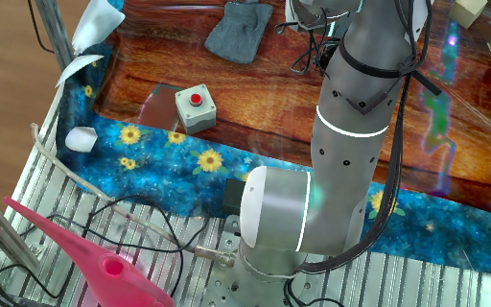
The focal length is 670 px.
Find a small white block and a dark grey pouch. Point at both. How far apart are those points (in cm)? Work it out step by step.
Small white block: at (81, 140), depth ≈ 149.7 cm
Dark grey pouch: at (248, 22), depth ≈ 165.2 cm
Difference across the image ≈ 47.7 cm
Depth difference = 165.2 - 149.7 = 15.5 cm
Straight-line distance = sqrt(difference across the image^2 + depth difference^2) = sqrt(47.7^2 + 15.5^2) = 50.2 cm
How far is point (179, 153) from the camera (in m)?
1.515
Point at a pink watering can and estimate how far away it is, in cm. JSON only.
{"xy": [121, 277], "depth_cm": 115.7}
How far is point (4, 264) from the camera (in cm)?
138.6
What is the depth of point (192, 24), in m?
1.667
